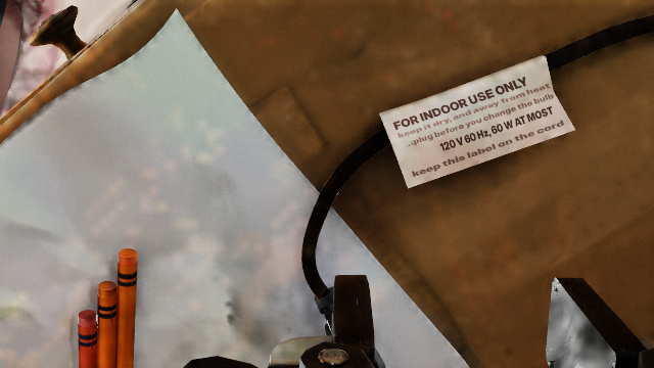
Input: aim check on the power cord seen at 440,132, tolerance 0.04 metres
Output: Yep
Input: aim check on pixel 532,305, tolerance 0.05 metres
Output: Nope
Input: Give me the depth of the orange crayon seen at 126,352. In meters, please.
Output: About 0.315 metres
Input: Does pointing the jaws straight at the orange crayon seen at 126,352 require an upward or a downward shift in the gripper camera image?
Output: Down
Input: left or right for pixel 196,319
Output: Left
Input: Where along the depth axis is the red crayon seen at 86,343, counting from the camera in meters?
Output: About 0.313 metres
Input: Looking at this frame, how far are the fingertips from pixel 69,219 in meters?
Output: About 0.187 metres
Input: What lateral and vertical jog brings the TCP onto the line toward the red crayon seen at 86,343 in meters?
Output: 0.131 metres left and 0.074 metres down
